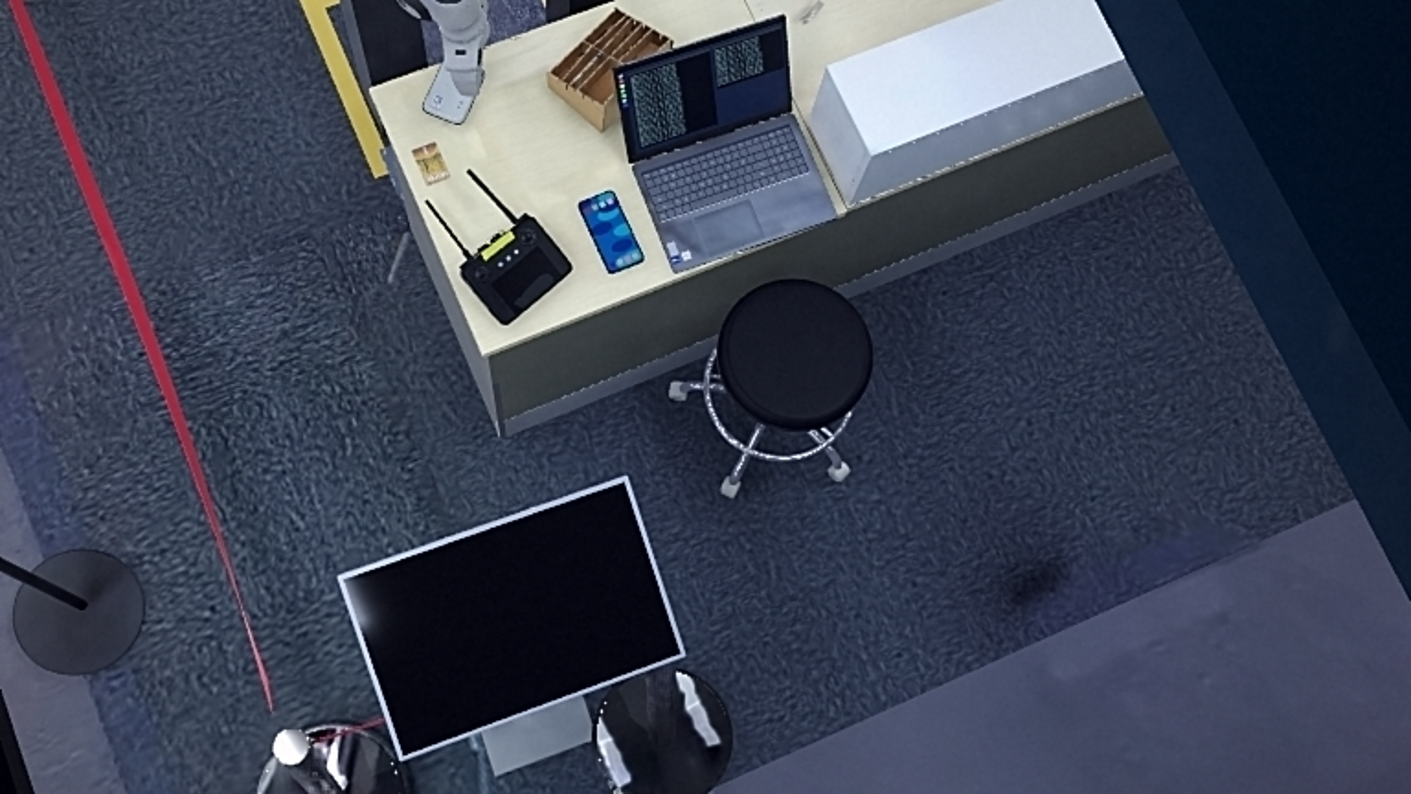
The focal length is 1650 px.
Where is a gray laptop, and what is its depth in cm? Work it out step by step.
Position in the image: (778, 166)
Edges: (692, 42), (756, 245)
Size in the image = √((756 − 692)² + (245 − 42)²) = 213 px
True size ≈ 41.9 cm
Depth = focal length × true size ÷ size in the image = 1650 × 41.9 ÷ 213 = 324.6 cm
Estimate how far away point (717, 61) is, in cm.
323.2
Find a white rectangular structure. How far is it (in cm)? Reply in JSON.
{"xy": [884, 131], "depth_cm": 312.7}
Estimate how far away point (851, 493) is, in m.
3.949
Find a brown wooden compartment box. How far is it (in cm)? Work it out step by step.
Position in the image: (618, 50)
Edges: (571, 107), (642, 24)
Size in the image = √((642 − 571)² + (107 − 24)²) = 109 px
True size ≈ 21.9 cm
Depth = focal length × true size ÷ size in the image = 1650 × 21.9 ÷ 109 = 331.5 cm
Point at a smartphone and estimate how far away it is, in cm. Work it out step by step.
Position in the image: (618, 236)
Edges: (593, 194), (627, 268)
Size in the image = √((627 − 593)² + (268 − 194)²) = 81 px
True size ≈ 16.8 cm
Depth = focal length × true size ÷ size in the image = 1650 × 16.8 ÷ 81 = 342.2 cm
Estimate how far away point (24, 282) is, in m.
3.917
